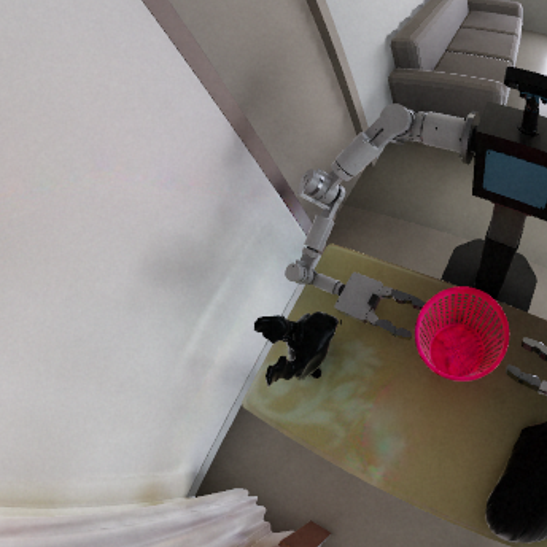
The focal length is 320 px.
range the black bin bag at pixel <522, 504> to pixel <498, 255> - 0.949 m.
nearer item, the black bin bag at pixel <522, 504> vs pixel <175, 511> - The black bin bag at pixel <522, 504>.
farther item, pixel <306, 310> vs the pink wastebasket at pixel <452, 361> - Pixel <306, 310>.
pixel <369, 299> depth (from camera) - 1.043 m.
pixel <457, 509> z-depth - 0.725 m.
camera range to pixel <320, 326> - 0.916 m.
pixel <376, 129>-pixel <498, 255> closer to camera - Pixel <376, 129>.
